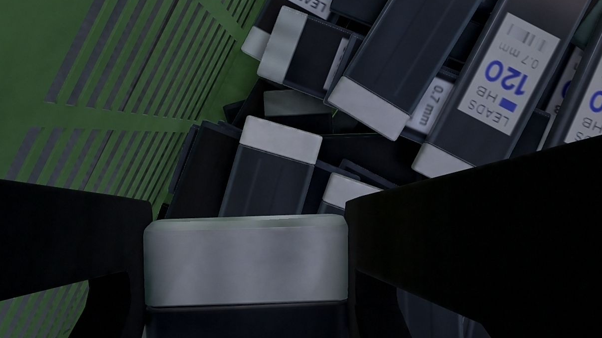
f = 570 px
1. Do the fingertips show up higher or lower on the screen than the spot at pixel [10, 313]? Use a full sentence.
The fingertips are higher in the frame.
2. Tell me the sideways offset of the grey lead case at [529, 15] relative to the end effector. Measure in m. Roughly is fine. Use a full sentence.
The sideways correction needed to align the end effector with the grey lead case at [529, 15] is 0.10 m right.
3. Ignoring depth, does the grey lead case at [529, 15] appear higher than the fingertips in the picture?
Yes.
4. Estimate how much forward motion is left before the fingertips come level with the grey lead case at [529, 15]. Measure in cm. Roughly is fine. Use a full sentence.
In the gripper's forward direction, the gap from the tips to the grey lead case at [529, 15] measures 14 cm.
